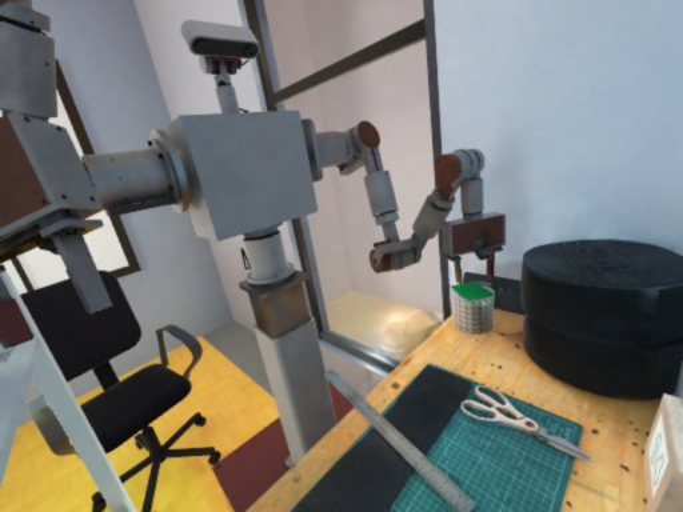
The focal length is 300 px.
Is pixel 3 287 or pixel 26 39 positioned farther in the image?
pixel 26 39

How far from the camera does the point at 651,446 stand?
44.0 centimetres

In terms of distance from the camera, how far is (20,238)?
10.27 inches

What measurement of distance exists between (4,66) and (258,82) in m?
1.149

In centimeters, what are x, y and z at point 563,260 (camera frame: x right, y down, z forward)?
(47.7, 1.0, 64.8)

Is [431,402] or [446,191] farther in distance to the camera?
[446,191]

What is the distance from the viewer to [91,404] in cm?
137.0

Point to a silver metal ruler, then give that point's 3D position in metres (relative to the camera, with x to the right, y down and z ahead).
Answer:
(359, 403), at (0.039, 0.322, 0.659)

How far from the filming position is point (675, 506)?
0.354 meters

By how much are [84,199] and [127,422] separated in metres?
1.365

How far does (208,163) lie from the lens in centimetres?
63.3

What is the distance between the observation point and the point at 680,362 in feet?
1.753

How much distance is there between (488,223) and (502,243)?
0.071 meters

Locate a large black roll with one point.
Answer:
(560, 355)

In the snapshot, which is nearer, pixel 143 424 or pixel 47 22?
pixel 47 22

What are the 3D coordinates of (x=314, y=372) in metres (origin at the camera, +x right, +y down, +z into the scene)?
(-0.083, 0.354, 0.916)

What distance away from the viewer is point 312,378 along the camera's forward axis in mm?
915

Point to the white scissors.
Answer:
(536, 428)

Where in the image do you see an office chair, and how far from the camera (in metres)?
(107, 338), 1.488 metres

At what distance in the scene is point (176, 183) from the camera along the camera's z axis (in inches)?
24.10

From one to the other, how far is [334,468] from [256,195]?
0.576 metres
